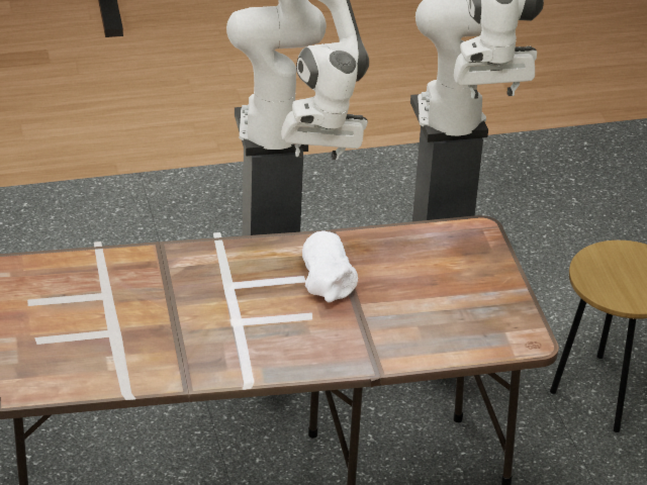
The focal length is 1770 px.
Prompt: depth of the stool @ (608,291)
Response: 4.93 metres.

Prompt: depth of the surface at (124,254)
Response: 4.55 metres.

Prompt: depth of the surface at (60,247)
Response: 5.72 metres.

Prompt: depth of the surface at (488,14)
Response: 4.25 metres.

Prompt: depth of the surface at (500,55)
Response: 4.30 metres.

